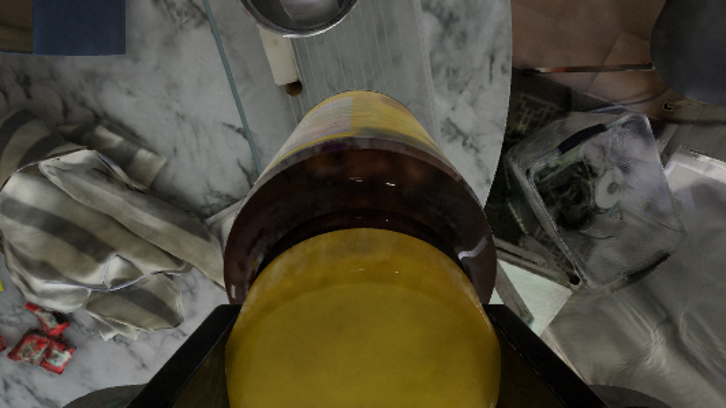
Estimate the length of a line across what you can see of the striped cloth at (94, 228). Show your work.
Actual span ≈ 29.6 cm
Endpoints: (14, 107), (160, 328)
Span in the image = sqrt((160 - 14)^2 + (328 - 107)^2) = 265 px
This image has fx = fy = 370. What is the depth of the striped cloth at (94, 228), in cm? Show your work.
Distance from the camera = focal length * actual span / span in the image = 370 * 29.6 / 265 = 41.3 cm
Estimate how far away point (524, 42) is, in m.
1.095
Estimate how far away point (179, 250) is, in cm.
41.4
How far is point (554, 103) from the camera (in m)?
1.142
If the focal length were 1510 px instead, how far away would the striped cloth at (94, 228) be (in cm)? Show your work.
Distance from the camera = focal length * actual span / span in the image = 1510 * 29.6 / 265 = 168.7 cm
